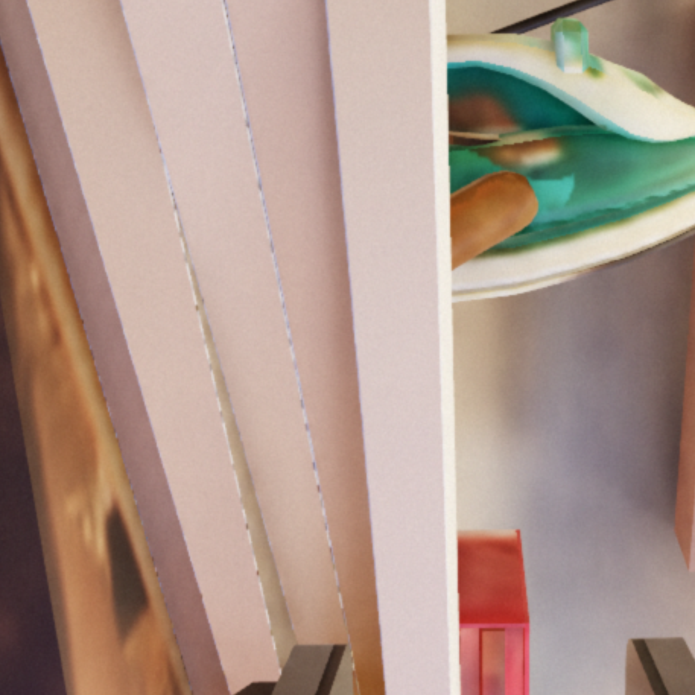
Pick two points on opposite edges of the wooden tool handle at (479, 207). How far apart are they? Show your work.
Physical size ≈ 3.2 cm
Edges: (467, 185), (499, 241)
Size in the image = √((499 - 467)² + (241 - 185)²) = 64 px
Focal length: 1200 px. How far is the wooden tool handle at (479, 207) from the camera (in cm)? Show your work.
Distance = focal length · physical size / size in the image = 1200 · 3.2 / 64 = 60.0 cm
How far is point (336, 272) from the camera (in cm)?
22.5
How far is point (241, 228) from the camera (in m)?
0.216
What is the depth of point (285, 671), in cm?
14.3
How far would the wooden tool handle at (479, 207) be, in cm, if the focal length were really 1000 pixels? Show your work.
Distance = focal length · physical size / size in the image = 1000 · 3.2 / 64 = 50.0 cm
